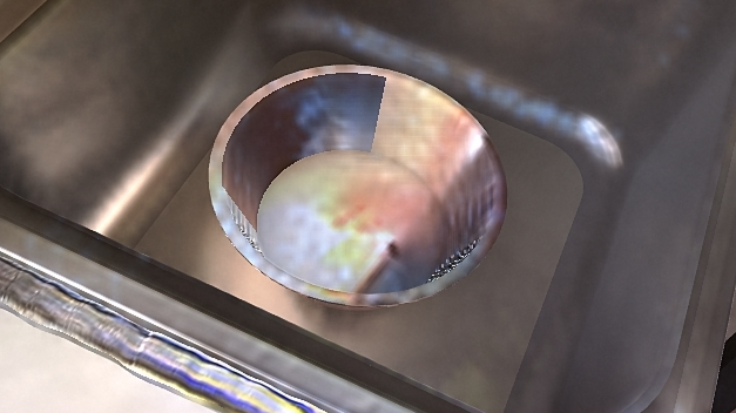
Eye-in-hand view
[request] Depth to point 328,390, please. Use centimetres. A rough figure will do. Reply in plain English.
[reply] It's about 32 centimetres away.
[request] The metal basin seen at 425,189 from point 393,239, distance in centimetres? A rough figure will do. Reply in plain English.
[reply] About 5 centimetres apart.
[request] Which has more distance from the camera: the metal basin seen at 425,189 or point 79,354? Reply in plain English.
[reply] The metal basin seen at 425,189, I'd say.
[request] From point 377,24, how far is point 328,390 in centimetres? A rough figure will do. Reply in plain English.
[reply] Roughly 42 centimetres in a straight line.
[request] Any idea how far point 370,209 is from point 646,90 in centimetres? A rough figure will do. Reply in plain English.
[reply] Looks like 22 centimetres.
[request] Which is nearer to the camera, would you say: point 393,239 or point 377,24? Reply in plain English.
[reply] Point 393,239, by the look of it.
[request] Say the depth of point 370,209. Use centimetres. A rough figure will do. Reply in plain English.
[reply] Estimated at 59 centimetres.
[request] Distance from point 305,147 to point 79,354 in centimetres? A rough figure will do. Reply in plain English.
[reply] I get 31 centimetres.
